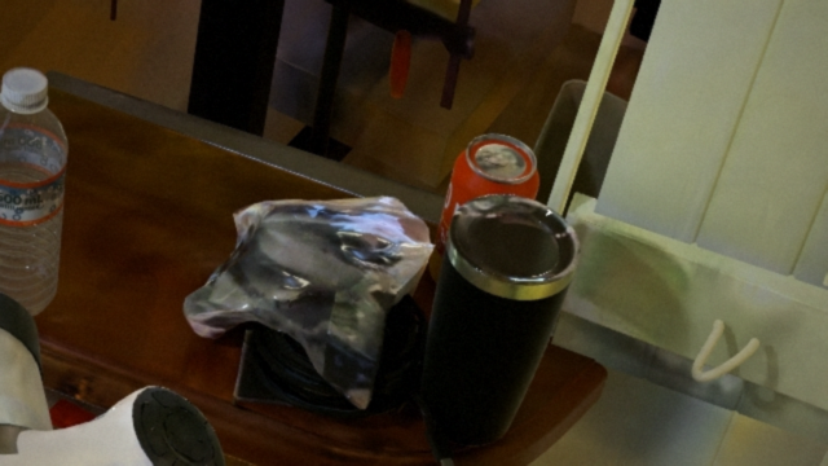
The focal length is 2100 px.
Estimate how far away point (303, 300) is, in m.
1.461
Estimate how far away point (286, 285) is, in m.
1.463
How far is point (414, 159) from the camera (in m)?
3.127
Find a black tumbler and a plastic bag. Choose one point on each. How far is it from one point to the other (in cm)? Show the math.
Black tumbler: at (466, 360), depth: about 142.6 cm
Plastic bag: at (294, 250), depth: about 149.5 cm
Gap across the image: about 14.2 cm
Depth gap = 149.5 - 142.6 = 6.9 cm
Distance = sqrt(gap across the image^2 + depth gap^2) = sqrt(14.2^2 + 6.9^2) = 15.8 cm
